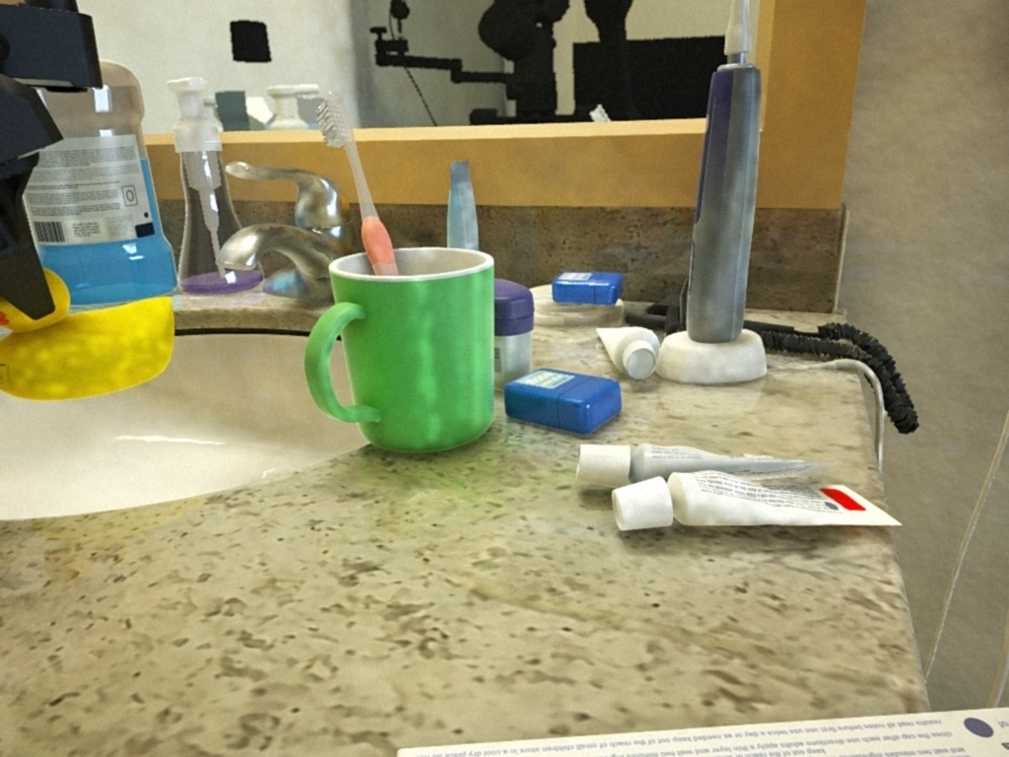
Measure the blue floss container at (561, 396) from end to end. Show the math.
Actual span ≈ 6.2 cm
Edge pixels: (503, 390), (620, 411)
Span in the image = √((620 − 503)² + (411 − 390)²) = 119 px
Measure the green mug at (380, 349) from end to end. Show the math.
Actual span ≈ 8.8 cm
Edge pixels: (305, 349), (493, 349)
Span in the image = 493 − 305 = 188 px
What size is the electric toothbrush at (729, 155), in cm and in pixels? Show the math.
Actual span ≈ 15.6 cm
Edge pixels: (711, 343), (740, 53)
Span in the image = √((740 − 711)² + (343 − 53)²) = 291 px
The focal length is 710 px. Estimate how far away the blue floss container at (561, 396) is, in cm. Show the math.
Depth = focal length × actual span ÷ span in the image = 710 × 6.2 ÷ 119 = 37.0 cm
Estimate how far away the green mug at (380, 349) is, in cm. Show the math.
Depth = focal length × actual span ÷ span in the image = 710 × 8.8 ÷ 188 = 33.2 cm
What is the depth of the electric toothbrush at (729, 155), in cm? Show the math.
Depth = focal length × actual span ÷ span in the image = 710 × 15.6 ÷ 291 = 38.1 cm
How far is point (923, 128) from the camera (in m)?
0.505
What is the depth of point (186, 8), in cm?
69.2
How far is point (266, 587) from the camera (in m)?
0.241
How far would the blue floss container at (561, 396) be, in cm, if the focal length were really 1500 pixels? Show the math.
Depth = focal length × actual span ÷ span in the image = 1500 × 6.2 ÷ 119 = 78.2 cm
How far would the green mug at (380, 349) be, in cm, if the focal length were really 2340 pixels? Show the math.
Depth = focal length × actual span ÷ span in the image = 2340 × 8.8 ÷ 188 = 109.5 cm
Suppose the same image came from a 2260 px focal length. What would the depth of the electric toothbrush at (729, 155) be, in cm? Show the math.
Depth = focal length × actual span ÷ span in the image = 2260 × 15.6 ÷ 291 = 121.2 cm
